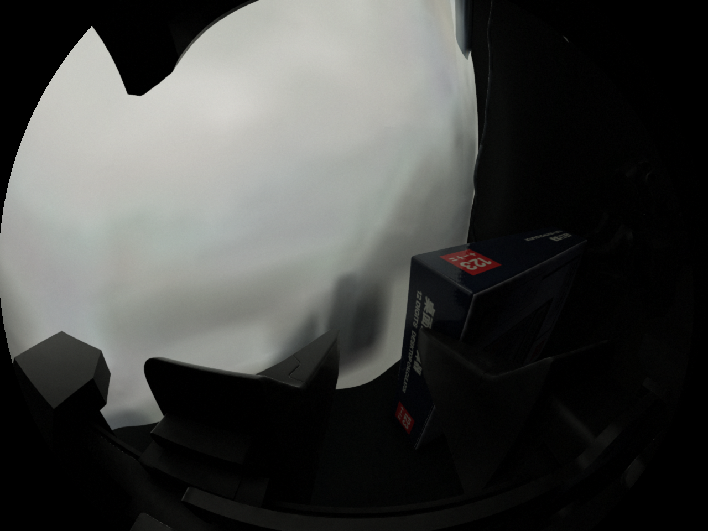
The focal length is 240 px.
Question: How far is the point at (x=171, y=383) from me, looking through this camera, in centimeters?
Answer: Maybe 3 centimeters.

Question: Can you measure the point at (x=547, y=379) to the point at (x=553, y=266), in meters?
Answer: Close to 0.12 meters.

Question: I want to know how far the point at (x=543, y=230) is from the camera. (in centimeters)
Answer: About 16 centimeters from the camera.

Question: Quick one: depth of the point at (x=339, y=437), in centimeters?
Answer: Approximately 15 centimeters.

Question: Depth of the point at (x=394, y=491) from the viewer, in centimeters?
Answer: Estimated at 11 centimeters.

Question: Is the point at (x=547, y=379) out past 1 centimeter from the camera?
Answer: yep

